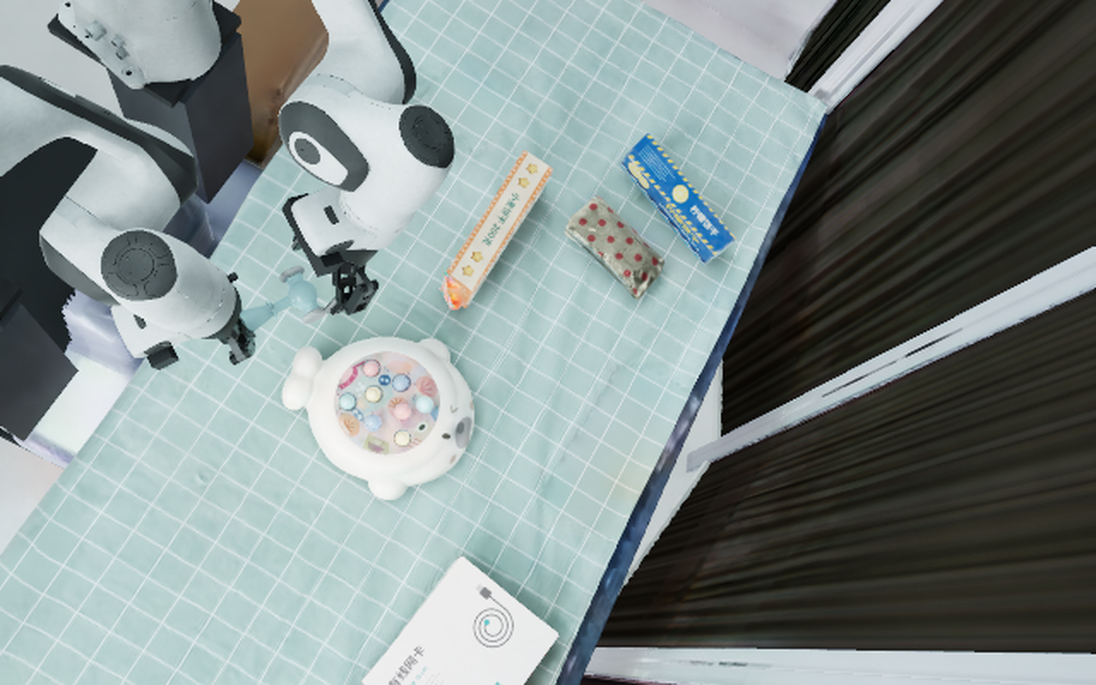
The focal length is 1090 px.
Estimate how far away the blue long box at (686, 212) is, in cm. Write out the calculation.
Real span ≈ 20.6 cm
Endpoints: (633, 147), (720, 253)
Apparent span = √((720 − 633)² + (253 − 147)²) = 137 px
Distance from the camera = focal length × real span / apparent span = 1090 × 20.6 / 137 = 163.9 cm
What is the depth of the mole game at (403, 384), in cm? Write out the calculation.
Real span ≈ 21.9 cm
Endpoints: (323, 450), (447, 349)
Apparent span = √((447 − 323)² + (450 − 349)²) = 160 px
Distance from the camera = focal length × real span / apparent span = 1090 × 21.9 / 160 = 149.2 cm
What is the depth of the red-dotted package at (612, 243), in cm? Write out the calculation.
Real span ≈ 15.4 cm
Endpoints: (577, 210), (654, 281)
Apparent span = √((654 − 577)² + (281 − 210)²) = 105 px
Distance from the camera = focal length × real span / apparent span = 1090 × 15.4 / 105 = 159.9 cm
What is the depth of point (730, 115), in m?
1.736
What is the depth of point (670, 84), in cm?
172.5
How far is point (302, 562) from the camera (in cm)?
142.7
